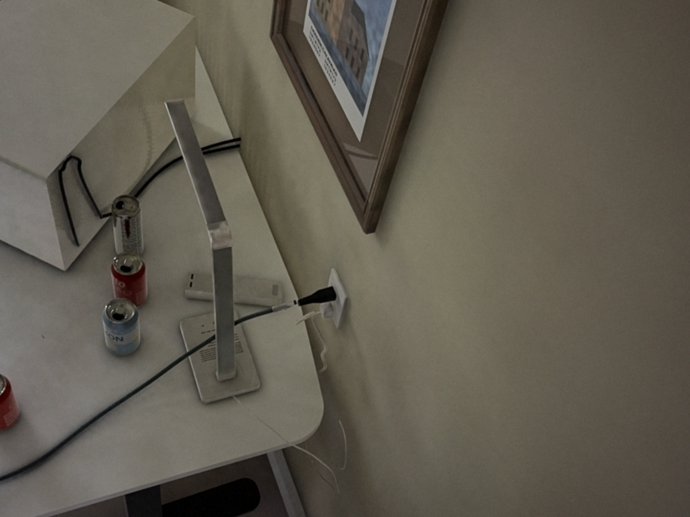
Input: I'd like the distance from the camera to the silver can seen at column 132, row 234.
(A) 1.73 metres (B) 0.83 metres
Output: A
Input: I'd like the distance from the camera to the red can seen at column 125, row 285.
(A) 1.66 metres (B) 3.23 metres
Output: A
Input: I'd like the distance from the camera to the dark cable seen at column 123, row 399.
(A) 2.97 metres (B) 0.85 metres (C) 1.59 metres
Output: C
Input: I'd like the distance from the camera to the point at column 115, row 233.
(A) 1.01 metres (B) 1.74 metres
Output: B
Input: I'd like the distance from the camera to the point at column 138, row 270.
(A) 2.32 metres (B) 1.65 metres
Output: B
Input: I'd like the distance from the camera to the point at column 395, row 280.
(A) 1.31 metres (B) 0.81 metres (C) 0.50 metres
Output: A
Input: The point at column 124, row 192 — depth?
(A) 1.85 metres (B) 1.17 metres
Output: A
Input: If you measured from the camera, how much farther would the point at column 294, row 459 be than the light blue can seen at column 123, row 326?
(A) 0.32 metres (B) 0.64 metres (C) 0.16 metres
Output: B
